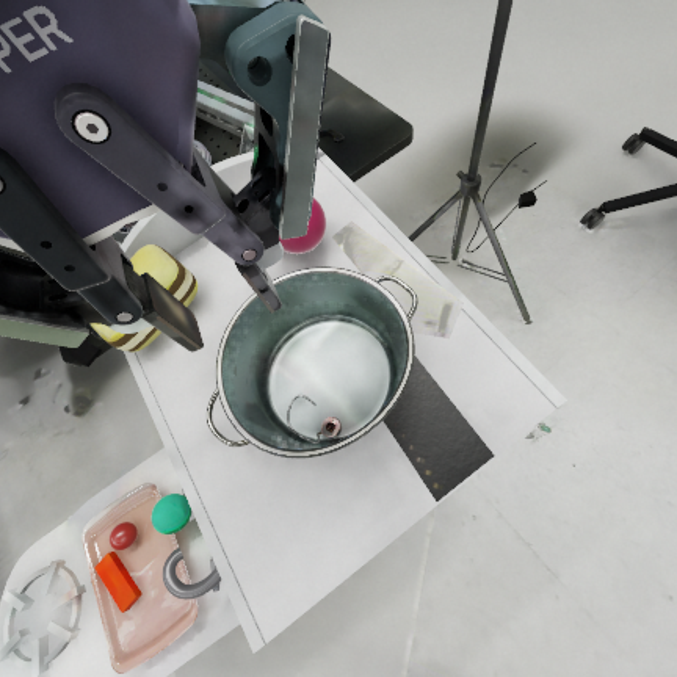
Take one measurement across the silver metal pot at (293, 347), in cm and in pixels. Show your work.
Real span ≈ 12.2 cm
Edges: (299, 458), (329, 266)
Span in pixels = √((329 − 299)² + (458 − 266)²) = 194 px
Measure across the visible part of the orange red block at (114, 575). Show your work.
Real span ≈ 9.0 cm
Edges: (103, 558), (133, 604)
Span in pixels = √((133 − 103)² + (604 − 558)²) = 55 px
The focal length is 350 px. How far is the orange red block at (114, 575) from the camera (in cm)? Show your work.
Depth = focal length × real span ÷ span in pixels = 350 × 9.0 ÷ 55 = 57.3 cm
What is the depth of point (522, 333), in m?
1.088
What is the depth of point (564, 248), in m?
1.167
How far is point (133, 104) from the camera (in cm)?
7.7
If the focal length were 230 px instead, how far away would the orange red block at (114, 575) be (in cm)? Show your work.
Depth = focal length × real span ÷ span in pixels = 230 × 9.0 ÷ 55 = 37.6 cm
